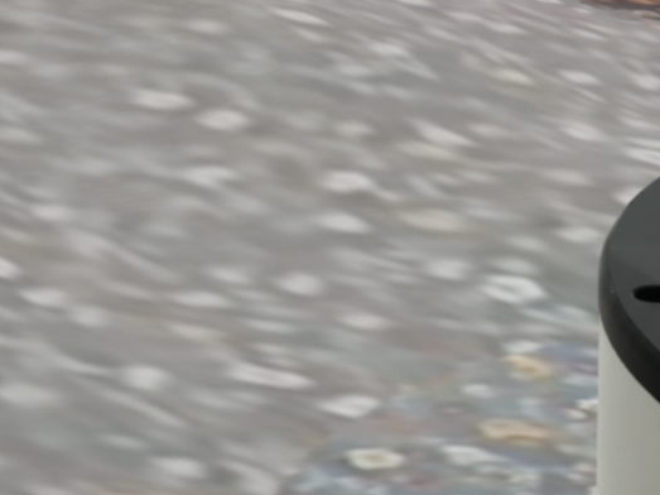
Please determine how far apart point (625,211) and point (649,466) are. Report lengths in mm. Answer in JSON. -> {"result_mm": 61}
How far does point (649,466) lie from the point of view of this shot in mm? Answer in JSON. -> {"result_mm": 317}
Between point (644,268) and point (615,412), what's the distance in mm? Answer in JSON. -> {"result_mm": 24}
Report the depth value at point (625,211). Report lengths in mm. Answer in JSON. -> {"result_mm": 367}
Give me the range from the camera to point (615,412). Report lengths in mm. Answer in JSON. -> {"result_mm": 331}
